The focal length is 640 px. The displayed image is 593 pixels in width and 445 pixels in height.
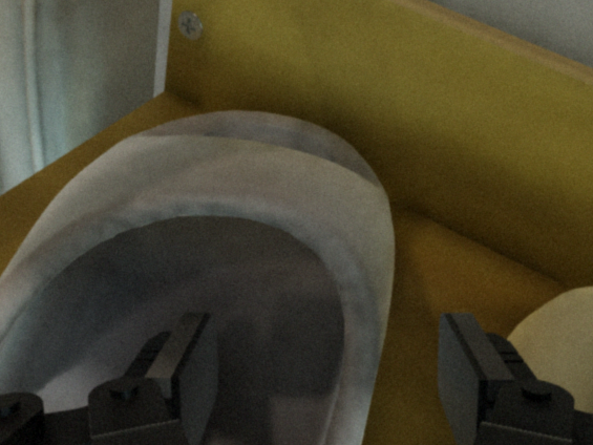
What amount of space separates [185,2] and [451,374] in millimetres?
194

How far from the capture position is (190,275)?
197 millimetres

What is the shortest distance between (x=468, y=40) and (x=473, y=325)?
0.389 feet

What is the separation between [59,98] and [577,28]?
315 millimetres

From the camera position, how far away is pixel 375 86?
0.246 meters

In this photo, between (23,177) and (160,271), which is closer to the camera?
(160,271)

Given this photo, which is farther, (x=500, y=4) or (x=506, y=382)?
(x=500, y=4)

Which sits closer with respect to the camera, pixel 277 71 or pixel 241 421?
pixel 241 421

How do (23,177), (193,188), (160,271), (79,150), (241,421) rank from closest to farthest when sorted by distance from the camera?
(193,188), (241,421), (160,271), (79,150), (23,177)

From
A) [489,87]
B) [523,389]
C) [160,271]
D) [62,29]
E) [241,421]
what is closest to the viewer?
[523,389]

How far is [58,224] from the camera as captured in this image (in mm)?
140

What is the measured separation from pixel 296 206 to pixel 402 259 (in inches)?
4.76

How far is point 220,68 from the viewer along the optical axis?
0.901ft

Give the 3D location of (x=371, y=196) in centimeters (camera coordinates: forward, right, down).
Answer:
(18.7, 2.2, -0.8)

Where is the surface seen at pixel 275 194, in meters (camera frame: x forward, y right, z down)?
(0.135, -0.004, -0.006)

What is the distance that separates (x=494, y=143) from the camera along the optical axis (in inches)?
9.27

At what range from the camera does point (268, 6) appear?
0.248 metres

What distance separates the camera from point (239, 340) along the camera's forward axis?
0.594 feet

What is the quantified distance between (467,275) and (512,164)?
4.6 cm

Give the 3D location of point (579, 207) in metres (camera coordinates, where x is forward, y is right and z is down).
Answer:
(0.234, 0.104, -0.006)

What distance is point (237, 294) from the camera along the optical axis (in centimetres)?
19.5

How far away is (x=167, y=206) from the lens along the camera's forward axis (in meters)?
0.131

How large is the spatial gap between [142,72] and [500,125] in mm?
361
